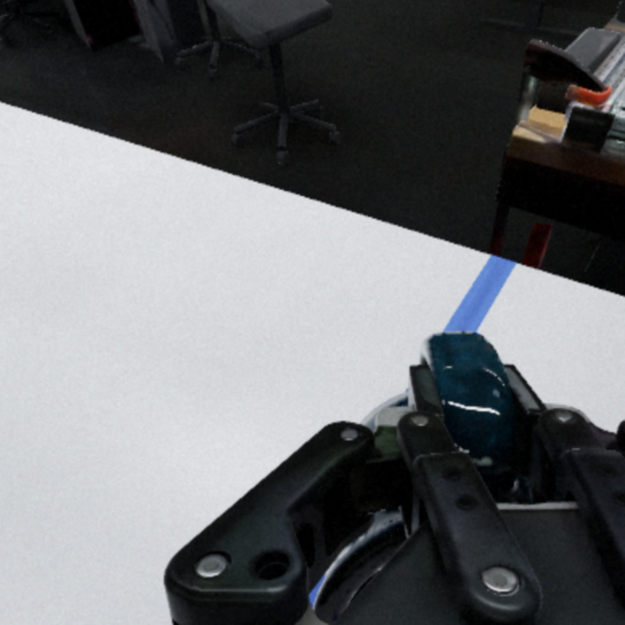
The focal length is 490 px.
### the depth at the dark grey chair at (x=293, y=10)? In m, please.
1.823

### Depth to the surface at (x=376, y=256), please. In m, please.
0.449

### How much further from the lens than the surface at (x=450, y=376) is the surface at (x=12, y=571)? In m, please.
0.138

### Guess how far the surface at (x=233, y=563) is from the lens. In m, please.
0.082

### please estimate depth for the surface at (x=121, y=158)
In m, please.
0.619

